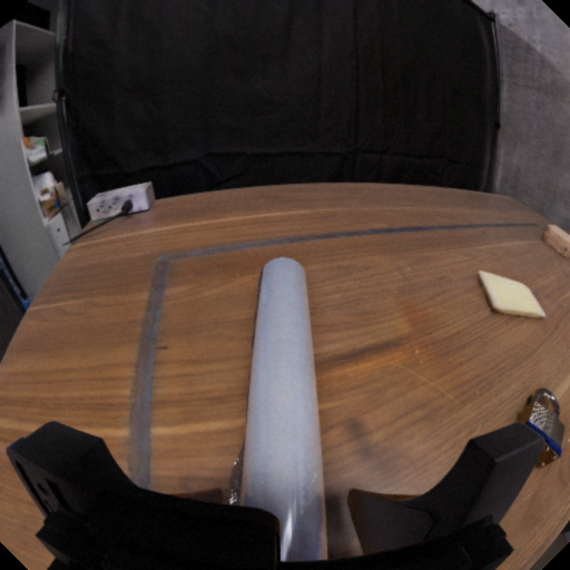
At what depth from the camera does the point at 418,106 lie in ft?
2.12

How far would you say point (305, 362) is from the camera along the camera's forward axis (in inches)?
6.69

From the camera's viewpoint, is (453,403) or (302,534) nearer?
(302,534)

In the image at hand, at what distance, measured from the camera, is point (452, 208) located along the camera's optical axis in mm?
546

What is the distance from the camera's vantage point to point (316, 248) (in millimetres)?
362

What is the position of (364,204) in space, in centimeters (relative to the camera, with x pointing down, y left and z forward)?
(-16.6, -16.4, 51.0)

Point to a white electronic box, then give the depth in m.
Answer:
[108,209], 0.446 m

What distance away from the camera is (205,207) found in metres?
0.48

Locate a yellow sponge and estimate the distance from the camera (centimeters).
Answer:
(514, 295), 26.8 centimeters

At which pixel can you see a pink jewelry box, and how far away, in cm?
(552,238), 43.4 cm

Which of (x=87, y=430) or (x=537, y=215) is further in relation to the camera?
(x=537, y=215)

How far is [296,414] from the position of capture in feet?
0.45

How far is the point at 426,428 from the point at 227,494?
0.500 feet

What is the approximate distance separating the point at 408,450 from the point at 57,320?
38.5 cm

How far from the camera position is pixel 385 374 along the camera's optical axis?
0.21m

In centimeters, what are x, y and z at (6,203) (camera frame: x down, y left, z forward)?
(-45.5, 154.9, 82.3)

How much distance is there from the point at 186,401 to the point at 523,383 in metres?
0.32

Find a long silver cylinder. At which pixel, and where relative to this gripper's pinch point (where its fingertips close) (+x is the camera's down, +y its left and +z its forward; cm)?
[292,453], offset (-3.5, -0.4, 0.0)

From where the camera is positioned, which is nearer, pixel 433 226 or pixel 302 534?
pixel 302 534

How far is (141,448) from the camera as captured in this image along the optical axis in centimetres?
14.7

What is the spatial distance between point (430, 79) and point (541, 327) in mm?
842
